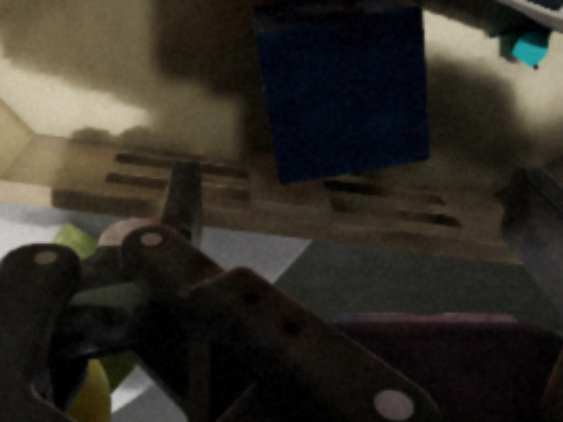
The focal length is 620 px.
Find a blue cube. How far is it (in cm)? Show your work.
Location: (320, 59)
Endpoints: (264, 96), (426, 69)
Apparent size = √((426 - 264)² + (96 - 69)²) = 164 px
Real size ≈ 5.4 cm
Depth = focal length · real size / apparent size = 620 · 5.4 / 164 = 20.4 cm
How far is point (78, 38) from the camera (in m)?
0.251
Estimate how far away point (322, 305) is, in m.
1.207
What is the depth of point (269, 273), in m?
0.305
